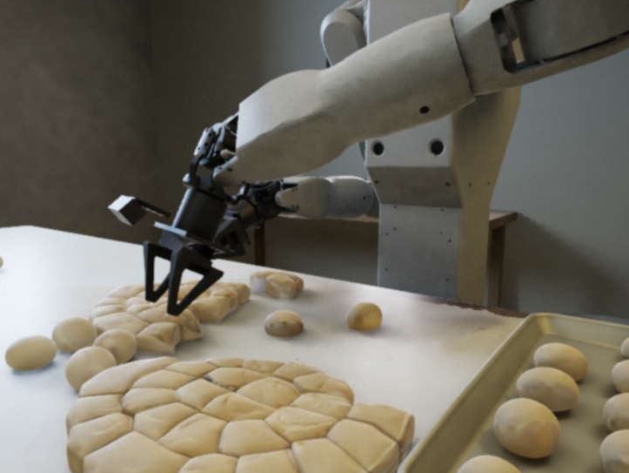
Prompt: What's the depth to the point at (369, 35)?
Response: About 88.2 centimetres

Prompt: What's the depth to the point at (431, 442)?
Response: About 35.4 centimetres

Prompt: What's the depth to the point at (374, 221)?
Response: About 249.5 centimetres

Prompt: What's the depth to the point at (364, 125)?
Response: About 52.4 centimetres

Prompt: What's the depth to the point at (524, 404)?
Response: About 38.9 centimetres

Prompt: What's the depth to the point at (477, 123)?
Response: About 87.9 centimetres

